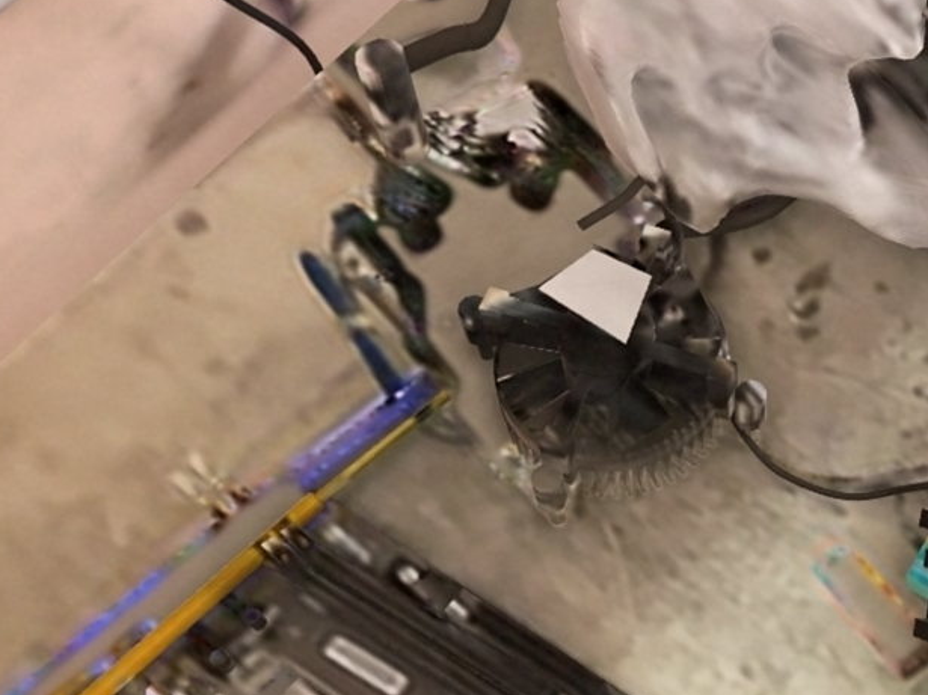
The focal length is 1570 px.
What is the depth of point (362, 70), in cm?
62.1
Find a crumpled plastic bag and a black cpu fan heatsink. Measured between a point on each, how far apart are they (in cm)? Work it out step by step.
Crumpled plastic bag: at (786, 74), depth: about 62.6 cm
Black cpu fan heatsink: at (643, 406), depth: about 57.1 cm
Offset in the image plane: about 14.7 cm
Depth offset = 62.6 - 57.1 = 5.5 cm
Distance = sqrt(offset in the image plane^2 + depth offset^2) = sqrt(14.7^2 + 5.5^2) = 15.7 cm
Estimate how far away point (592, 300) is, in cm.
57.4
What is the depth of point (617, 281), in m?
0.579
